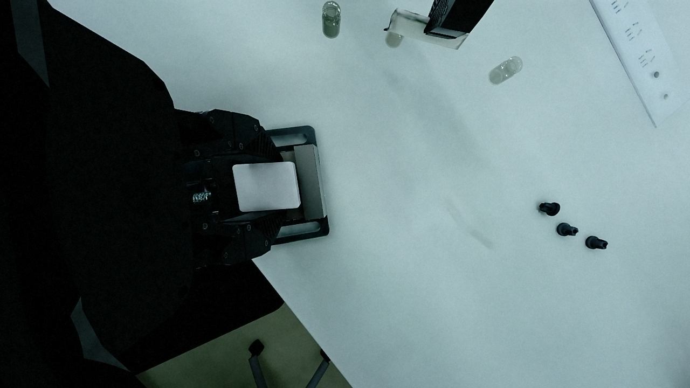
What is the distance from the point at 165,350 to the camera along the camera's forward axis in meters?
0.662

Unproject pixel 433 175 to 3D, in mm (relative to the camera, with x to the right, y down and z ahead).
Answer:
(117, -24, 269)

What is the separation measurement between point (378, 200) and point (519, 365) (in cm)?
32.4

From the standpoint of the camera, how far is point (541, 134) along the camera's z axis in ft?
0.919

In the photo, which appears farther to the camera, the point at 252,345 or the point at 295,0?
the point at 252,345

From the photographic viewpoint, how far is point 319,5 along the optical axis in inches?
9.64

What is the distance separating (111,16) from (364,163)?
0.329 m

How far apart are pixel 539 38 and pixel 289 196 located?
1.273 feet

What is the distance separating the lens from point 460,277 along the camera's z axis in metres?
0.280

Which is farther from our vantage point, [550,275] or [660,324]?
[660,324]

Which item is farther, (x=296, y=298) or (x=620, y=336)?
(x=620, y=336)

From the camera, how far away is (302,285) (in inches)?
10.27

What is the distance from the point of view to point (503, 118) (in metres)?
0.274

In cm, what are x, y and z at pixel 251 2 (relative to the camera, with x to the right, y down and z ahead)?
(-11.0, -22.6, 23.8)

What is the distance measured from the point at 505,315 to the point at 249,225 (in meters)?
0.365

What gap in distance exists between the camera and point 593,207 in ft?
0.962

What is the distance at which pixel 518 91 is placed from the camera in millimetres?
274
